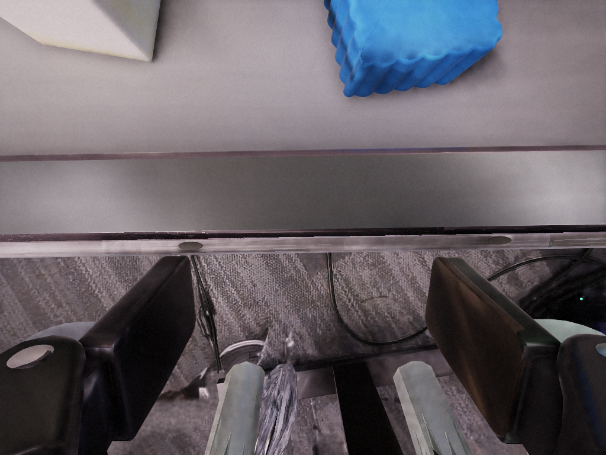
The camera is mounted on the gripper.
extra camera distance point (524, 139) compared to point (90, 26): 2.4 cm
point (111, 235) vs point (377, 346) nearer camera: Point (111, 235)
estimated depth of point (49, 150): 13.9 cm
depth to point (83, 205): 6.7 cm
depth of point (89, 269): 81.7 cm
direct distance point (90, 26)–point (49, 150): 5.4 cm
